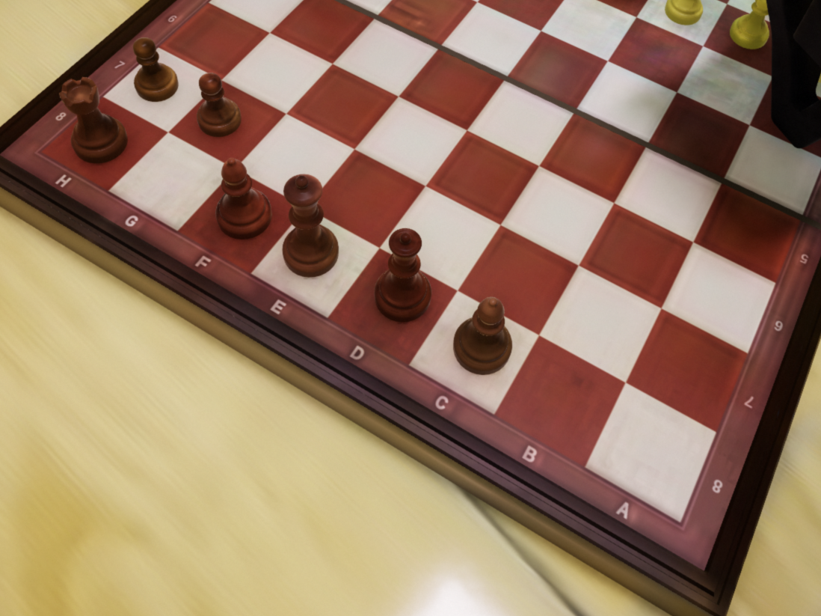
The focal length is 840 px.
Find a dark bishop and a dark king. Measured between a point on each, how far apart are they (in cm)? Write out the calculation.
Dark bishop: at (245, 212), depth ≈ 23.3 cm
Dark king: at (309, 253), depth ≈ 22.8 cm
Difference across the image ≈ 2.2 cm
Depth difference = 23.3 − 22.8 = 0.5 cm
Straight-line distance = √(difference across the image² + depth difference²) = √(2.2² + 0.5²) = 2.3 cm
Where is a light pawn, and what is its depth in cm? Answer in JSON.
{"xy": [746, 25], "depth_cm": 29.3}
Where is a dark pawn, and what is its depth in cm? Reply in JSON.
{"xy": [156, 74], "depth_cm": 26.0}
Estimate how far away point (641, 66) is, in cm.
28.8
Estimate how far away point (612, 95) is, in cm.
27.9
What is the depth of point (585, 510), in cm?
20.2
